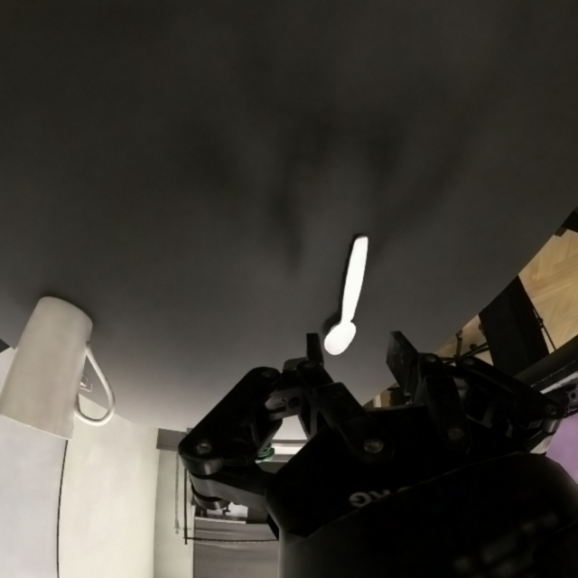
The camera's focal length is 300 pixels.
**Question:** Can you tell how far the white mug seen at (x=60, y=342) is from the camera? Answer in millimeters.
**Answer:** 214 millimeters

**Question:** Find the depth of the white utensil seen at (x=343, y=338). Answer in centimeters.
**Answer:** 27.5 centimeters

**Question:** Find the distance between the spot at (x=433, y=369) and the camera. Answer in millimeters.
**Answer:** 114 millimeters

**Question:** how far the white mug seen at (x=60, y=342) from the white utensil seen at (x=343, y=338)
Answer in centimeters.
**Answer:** 27.0 centimeters

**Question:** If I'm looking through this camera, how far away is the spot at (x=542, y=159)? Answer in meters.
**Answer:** 0.113 meters

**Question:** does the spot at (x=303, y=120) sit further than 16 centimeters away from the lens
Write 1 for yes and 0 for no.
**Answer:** 0

